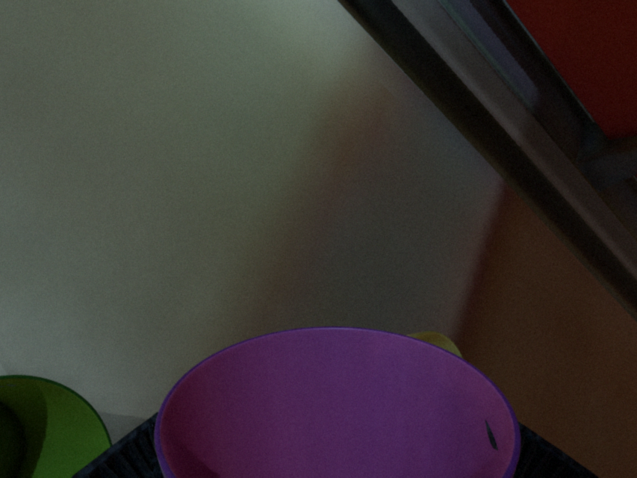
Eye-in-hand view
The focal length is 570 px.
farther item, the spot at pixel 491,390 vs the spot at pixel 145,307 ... spot at pixel 145,307
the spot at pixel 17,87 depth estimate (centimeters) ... 28
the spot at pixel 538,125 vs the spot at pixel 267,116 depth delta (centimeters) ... 15
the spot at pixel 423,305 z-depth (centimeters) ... 46
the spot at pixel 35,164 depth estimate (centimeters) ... 28
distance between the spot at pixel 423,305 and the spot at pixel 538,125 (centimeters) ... 21
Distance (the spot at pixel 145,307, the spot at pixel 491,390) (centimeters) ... 22
